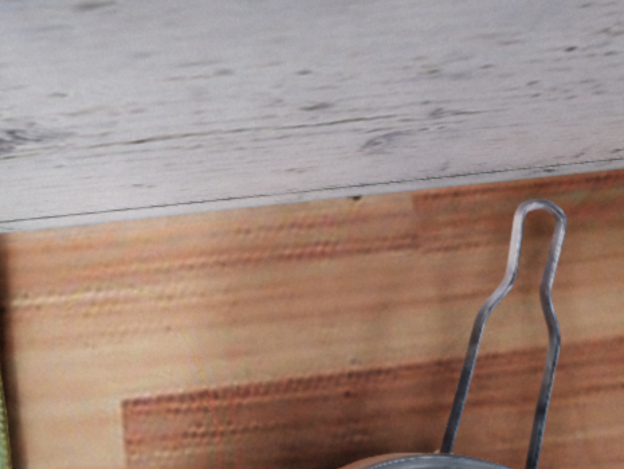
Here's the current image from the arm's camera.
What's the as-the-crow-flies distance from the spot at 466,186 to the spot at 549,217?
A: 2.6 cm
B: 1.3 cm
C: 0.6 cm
A
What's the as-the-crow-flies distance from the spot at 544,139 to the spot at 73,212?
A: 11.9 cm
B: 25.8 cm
A
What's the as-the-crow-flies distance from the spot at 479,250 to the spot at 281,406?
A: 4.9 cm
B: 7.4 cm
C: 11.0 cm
B
